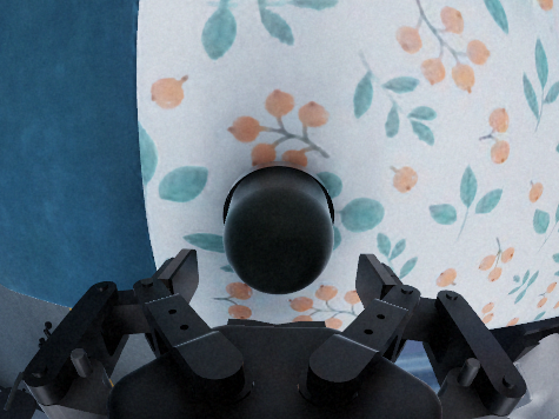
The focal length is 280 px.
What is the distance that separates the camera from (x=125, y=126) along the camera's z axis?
194 millimetres

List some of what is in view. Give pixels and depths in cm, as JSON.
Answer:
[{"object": "black round container", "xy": [300, 239], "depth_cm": 15.4}]

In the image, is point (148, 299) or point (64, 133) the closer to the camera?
point (148, 299)

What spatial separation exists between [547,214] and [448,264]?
0.481 feet

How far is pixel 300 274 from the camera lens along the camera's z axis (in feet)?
0.538

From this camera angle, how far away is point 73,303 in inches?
11.10

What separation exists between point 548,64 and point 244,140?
0.290 m

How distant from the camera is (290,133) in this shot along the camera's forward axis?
0.198m

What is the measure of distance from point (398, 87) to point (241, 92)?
0.365ft

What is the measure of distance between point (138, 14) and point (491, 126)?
29.0 centimetres

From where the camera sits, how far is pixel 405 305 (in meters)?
0.090

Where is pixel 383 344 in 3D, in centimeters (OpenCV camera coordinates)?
(2.7, 3.4, 6.4)

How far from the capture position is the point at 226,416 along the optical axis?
4.8cm

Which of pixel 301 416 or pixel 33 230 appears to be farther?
pixel 33 230

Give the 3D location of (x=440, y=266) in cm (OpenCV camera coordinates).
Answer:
(16.3, 5.5, 25.1)

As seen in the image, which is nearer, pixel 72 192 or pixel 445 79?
pixel 445 79

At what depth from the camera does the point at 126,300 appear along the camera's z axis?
3.74 inches

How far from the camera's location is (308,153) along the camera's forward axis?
205 mm
